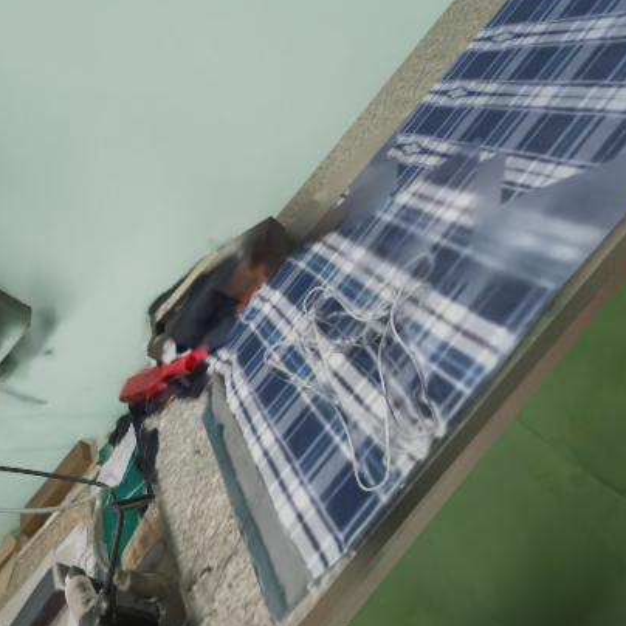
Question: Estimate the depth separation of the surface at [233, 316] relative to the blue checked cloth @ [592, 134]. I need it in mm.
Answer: about 451 millimetres

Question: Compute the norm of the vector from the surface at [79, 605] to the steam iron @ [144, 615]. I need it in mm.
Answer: about 84 millimetres

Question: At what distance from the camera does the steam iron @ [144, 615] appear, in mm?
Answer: about 763 millimetres

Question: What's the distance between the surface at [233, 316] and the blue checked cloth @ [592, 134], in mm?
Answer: about 717 millimetres

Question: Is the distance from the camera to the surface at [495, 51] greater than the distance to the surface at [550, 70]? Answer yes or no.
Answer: yes

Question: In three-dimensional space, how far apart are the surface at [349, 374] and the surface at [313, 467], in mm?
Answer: about 131 millimetres

